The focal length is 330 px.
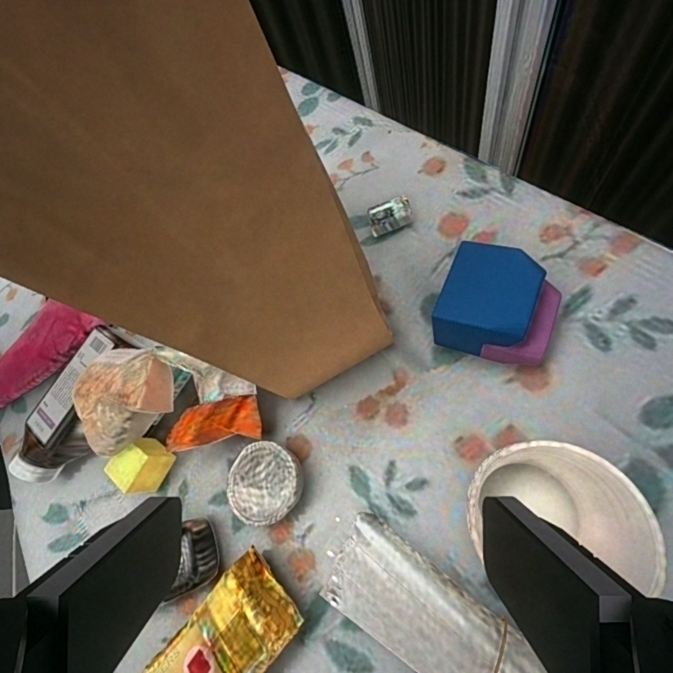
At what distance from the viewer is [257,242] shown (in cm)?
14.6

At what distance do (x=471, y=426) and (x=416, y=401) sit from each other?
4.3cm

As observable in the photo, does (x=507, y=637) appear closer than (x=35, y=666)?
No

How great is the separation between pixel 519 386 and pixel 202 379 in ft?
0.820

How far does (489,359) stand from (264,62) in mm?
231

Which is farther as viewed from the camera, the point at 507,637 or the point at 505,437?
the point at 505,437

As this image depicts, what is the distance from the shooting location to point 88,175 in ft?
0.324

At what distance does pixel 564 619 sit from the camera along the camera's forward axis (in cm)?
5.7

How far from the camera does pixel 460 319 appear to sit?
21.7 centimetres

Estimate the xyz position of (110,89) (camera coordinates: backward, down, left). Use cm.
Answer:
(-8.8, -6.6, 6.0)

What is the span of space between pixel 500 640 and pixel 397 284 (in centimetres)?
24.8

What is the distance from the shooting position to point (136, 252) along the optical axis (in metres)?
0.122

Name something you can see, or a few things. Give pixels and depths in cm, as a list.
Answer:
- small yellow block (147, 456): 27.8 cm
- gold snack package (251, 638): 20.1 cm

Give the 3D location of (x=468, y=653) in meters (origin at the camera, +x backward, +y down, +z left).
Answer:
(-0.172, 0.166, -0.069)

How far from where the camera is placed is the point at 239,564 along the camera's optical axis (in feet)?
0.735

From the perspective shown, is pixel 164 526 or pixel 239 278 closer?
pixel 164 526

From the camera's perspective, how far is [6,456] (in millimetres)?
373

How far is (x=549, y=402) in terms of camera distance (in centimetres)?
23.4
